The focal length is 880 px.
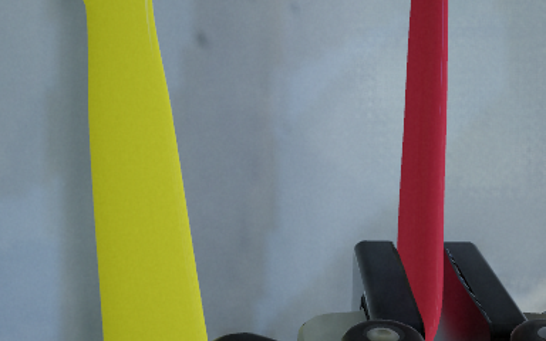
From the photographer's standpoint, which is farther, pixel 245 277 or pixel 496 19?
pixel 496 19

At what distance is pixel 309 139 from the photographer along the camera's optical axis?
0.185 m

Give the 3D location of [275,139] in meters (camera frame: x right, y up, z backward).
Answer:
(0.000, 0.006, -0.182)

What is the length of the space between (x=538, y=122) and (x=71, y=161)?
113 mm

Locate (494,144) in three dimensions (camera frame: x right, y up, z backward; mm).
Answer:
(52, 6, -207)

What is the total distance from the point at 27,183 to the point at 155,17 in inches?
1.56

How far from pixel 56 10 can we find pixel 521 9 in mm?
109

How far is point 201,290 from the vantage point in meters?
0.178

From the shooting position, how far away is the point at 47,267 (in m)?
0.164

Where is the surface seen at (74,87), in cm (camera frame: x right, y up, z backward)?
(-3.7, 1.5, -16.3)

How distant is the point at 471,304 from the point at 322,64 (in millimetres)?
65

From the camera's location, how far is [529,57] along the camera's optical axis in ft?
0.686

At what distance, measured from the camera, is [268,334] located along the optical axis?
7.30 inches

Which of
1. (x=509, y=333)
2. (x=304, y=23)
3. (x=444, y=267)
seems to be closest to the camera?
(x=509, y=333)

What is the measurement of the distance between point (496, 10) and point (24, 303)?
0.123 meters

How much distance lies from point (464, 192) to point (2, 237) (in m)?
0.104

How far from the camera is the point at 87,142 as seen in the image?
165 mm

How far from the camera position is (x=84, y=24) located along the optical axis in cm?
16.3

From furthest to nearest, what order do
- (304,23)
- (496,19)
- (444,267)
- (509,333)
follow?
1. (496,19)
2. (304,23)
3. (444,267)
4. (509,333)

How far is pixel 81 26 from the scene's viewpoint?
16.2 cm

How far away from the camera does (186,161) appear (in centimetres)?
17.4

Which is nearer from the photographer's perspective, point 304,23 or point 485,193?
point 304,23

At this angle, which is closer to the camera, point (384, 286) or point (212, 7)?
point (384, 286)
